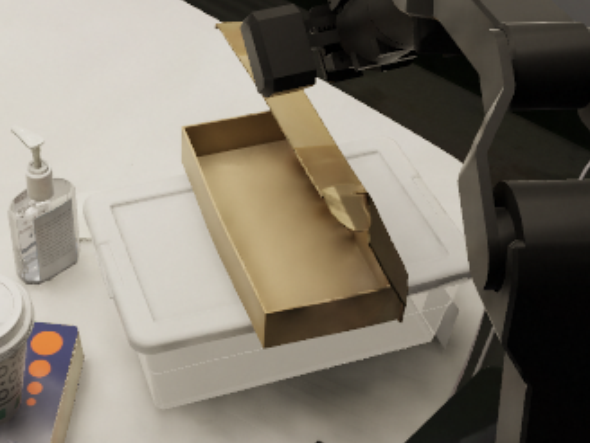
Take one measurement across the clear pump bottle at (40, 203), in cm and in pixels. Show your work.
Physical span ≈ 6.9 cm
Opposite edges: (9, 206), (77, 201)
Span in pixels = √((77 − 9)² + (206 − 201)²) = 68 px
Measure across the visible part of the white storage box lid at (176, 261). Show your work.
Physical span ≈ 10.9 cm
Opposite edges: (108, 290), (214, 246)
Span in pixels = √((214 − 108)² + (290 − 246)²) = 115 px
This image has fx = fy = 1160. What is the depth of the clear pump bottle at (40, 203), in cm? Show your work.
Depth = focal length × physical span ÷ span in pixels = 1160 × 6.9 ÷ 68 = 117.7 cm
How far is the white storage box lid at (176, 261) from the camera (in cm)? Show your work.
Depth = focal length × physical span ÷ span in pixels = 1160 × 10.9 ÷ 115 = 109.9 cm
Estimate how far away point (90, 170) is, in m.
1.349
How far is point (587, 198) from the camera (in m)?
0.476
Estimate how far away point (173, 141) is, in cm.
139.0
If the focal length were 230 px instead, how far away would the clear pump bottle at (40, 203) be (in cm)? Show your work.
Depth = focal length × physical span ÷ span in pixels = 230 × 6.9 ÷ 68 = 23.3 cm
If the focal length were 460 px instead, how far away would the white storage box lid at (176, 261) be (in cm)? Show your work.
Depth = focal length × physical span ÷ span in pixels = 460 × 10.9 ÷ 115 = 43.6 cm
